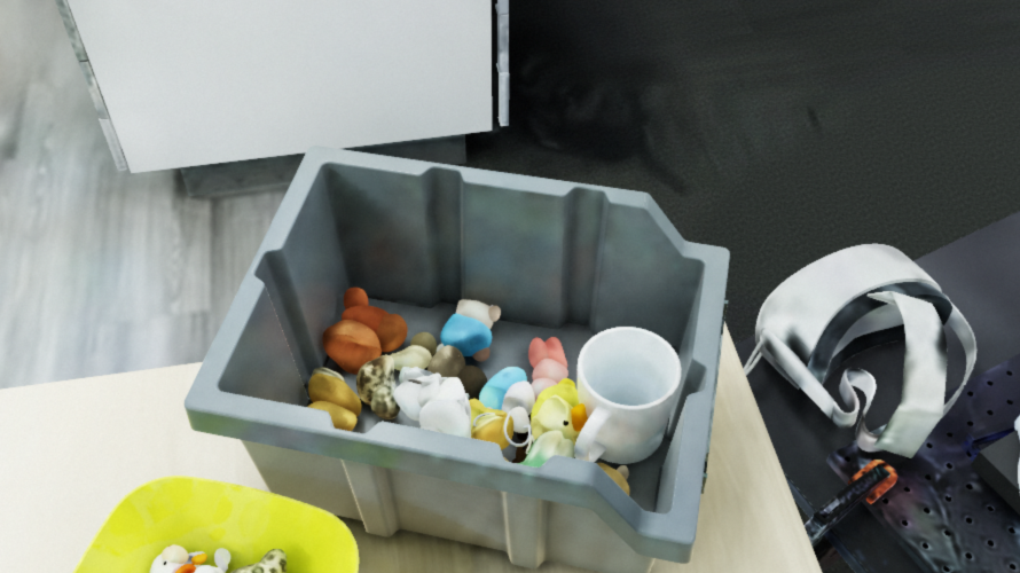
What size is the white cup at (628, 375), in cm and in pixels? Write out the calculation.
Real size: about 11.3 cm
Edge pixels: (625, 464), (631, 326)
Apparent size = sqrt((631 - 625)^2 + (464 - 326)^2) = 138 px
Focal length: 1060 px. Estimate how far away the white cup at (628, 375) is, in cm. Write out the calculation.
Depth = focal length * real size / apparent size = 1060 * 11.3 / 138 = 86.8 cm
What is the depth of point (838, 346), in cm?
102.5
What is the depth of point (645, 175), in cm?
234.9
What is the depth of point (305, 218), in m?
0.855
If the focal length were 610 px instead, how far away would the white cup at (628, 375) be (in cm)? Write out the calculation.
Depth = focal length * real size / apparent size = 610 * 11.3 / 138 = 49.9 cm
